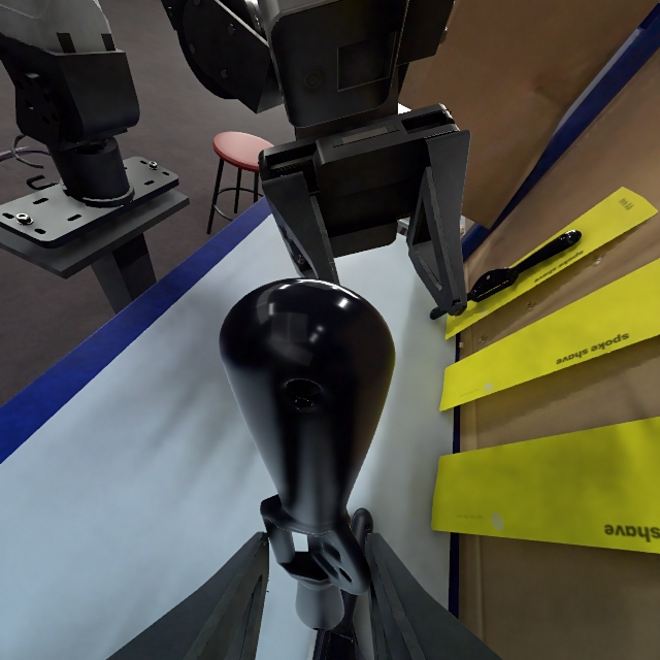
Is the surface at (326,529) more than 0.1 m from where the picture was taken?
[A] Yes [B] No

[B] No

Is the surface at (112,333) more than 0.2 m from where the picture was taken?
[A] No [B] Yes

[B] Yes

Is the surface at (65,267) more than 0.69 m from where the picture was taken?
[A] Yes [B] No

[B] No

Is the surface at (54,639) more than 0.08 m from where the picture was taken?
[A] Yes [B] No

[A] Yes

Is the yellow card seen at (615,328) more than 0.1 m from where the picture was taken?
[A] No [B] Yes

[B] Yes

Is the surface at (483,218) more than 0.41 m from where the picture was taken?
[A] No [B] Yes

[B] Yes

